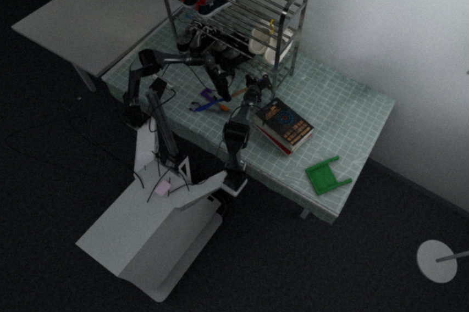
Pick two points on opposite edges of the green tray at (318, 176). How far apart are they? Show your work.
Physical size ≈ 14.6 cm
Edges: (322, 161), (334, 188)
Size in pixels = sqrt((334 - 322)^2 + (188 - 161)^2) = 30 px
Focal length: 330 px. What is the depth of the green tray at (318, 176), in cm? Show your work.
Distance from the camera = focal length * physical size / size in pixels = 330 * 14.6 / 30 = 160.6 cm
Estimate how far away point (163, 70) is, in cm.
183.9
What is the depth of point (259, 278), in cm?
209.8
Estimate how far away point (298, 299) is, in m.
2.06
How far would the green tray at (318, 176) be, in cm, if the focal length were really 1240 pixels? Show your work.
Distance from the camera = focal length * physical size / size in pixels = 1240 * 14.6 / 30 = 603.5 cm
